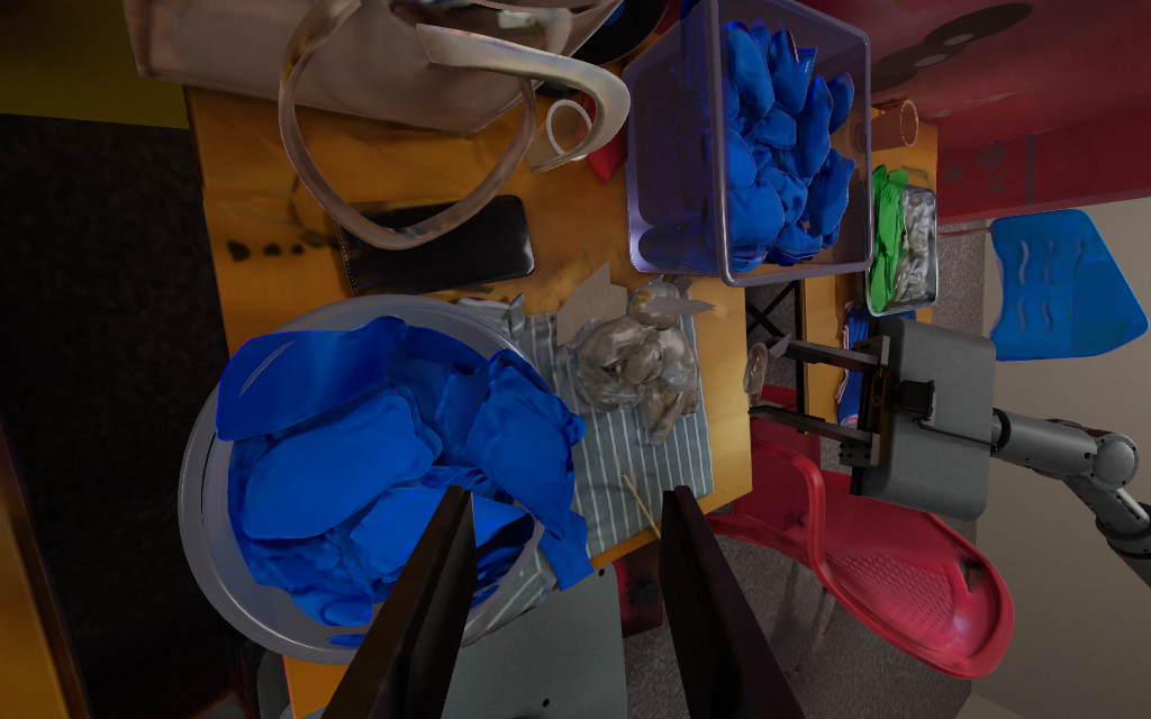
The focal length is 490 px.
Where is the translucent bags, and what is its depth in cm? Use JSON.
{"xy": [636, 369], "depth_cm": 49.8}
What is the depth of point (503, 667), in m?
0.68
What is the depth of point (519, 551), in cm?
37.2
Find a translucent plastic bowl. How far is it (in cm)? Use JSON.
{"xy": [248, 601], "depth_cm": 27.5}
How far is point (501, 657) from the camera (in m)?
0.68
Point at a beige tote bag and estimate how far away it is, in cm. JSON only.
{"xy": [485, 69], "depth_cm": 20.3}
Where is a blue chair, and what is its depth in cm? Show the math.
Location: (1082, 285)
Opposite edges: (1012, 215), (1080, 357)
Apparent span = sqrt((1080 - 1012)^2 + (357 - 215)^2) = 157 px
Actual span ≈ 39.6 cm
Distance = focal length * actual span / apparent span = 490 * 39.6 / 157 = 123.6 cm
